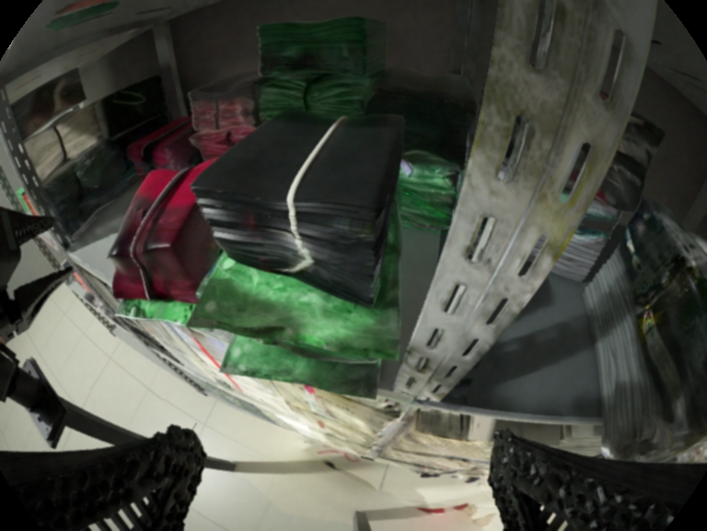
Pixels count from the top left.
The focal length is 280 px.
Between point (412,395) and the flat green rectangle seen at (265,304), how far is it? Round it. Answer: About 8 inches
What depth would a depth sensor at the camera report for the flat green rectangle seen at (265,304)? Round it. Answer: About 10 inches
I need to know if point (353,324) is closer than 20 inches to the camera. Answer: Yep
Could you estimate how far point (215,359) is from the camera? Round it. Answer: About 20 inches
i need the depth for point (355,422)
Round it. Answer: About 18 inches
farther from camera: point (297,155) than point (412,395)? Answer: Nope
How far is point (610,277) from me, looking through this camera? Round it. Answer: About 13 inches
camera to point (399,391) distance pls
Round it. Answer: About 12 inches
